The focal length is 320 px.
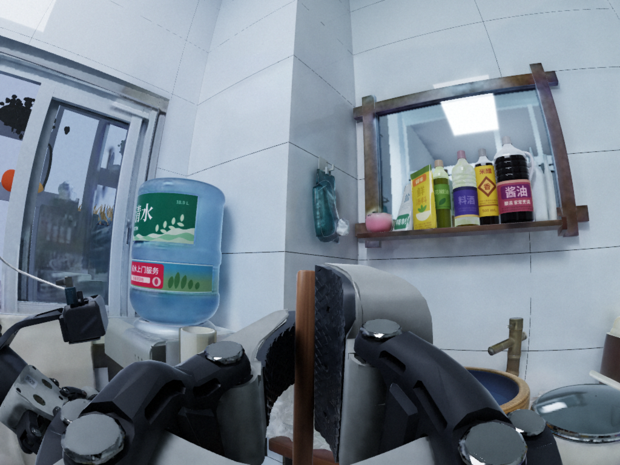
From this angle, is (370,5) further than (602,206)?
Yes

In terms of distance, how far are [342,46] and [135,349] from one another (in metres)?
1.341

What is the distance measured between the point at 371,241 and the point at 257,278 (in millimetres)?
440

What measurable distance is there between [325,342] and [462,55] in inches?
50.52

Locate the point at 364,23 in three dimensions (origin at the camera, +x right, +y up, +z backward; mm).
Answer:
(259, 986, -1257)

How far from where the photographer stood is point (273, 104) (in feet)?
3.007

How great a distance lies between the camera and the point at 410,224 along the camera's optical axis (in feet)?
3.177

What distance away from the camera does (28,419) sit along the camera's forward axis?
0.136m

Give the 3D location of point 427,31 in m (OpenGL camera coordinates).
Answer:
(0.489, 0.838, -1.074)

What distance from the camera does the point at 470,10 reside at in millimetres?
964

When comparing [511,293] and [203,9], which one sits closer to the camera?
[511,293]

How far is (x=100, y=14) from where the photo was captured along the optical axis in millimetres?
790

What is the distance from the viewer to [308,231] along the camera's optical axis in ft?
2.961

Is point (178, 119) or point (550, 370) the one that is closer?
point (550, 370)

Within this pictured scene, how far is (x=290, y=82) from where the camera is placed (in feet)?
2.908

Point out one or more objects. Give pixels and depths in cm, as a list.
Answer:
- cooking wine bottle (469, 195): 84.9 cm
- yellow packet (421, 211): 93.6 cm
- water jug (188, 281): 76.4 cm
- soy sauce jug (515, 171): 75.5 cm
- oil bottle (444, 217): 90.6 cm
- hanging pouch (326, 194): 95.4 cm

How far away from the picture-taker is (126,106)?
3.121ft

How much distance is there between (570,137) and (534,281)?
0.482 metres
